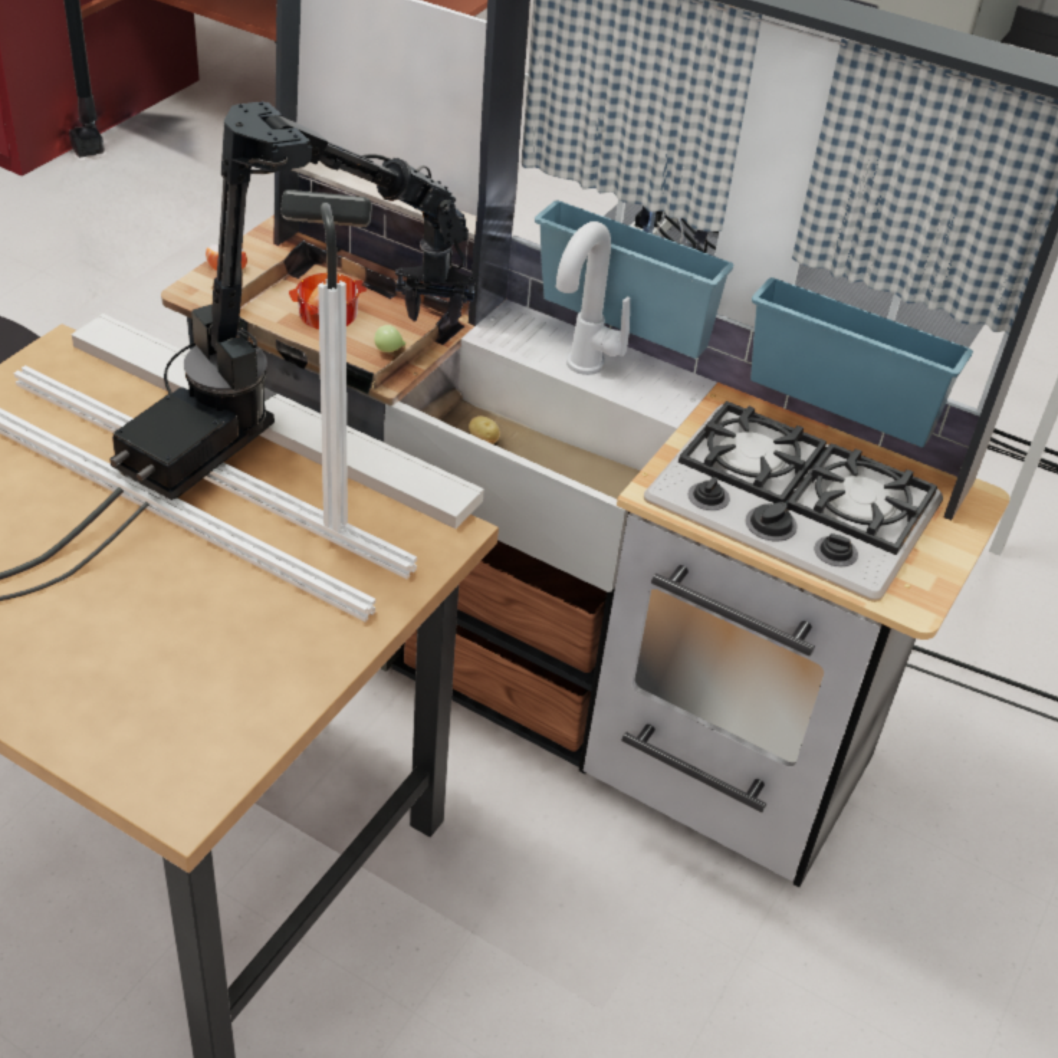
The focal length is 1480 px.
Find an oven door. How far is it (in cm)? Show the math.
Pixel: (752, 738)
Opposite edges: (605, 649), (837, 752)
Size in pixels = sqrt((837 - 605)**2 + (752 - 649)**2) = 254 px
Actual size ~ 31.3 cm
Depth = focal length * actual size / size in pixels = 1480 * 31.3 / 254 = 182.4 cm
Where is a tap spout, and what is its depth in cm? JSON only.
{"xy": [592, 236], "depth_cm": 175.2}
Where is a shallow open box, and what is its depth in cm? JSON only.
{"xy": [362, 383], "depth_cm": 187.5}
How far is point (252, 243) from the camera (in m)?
2.12
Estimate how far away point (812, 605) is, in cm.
165.9
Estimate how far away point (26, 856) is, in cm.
196.2
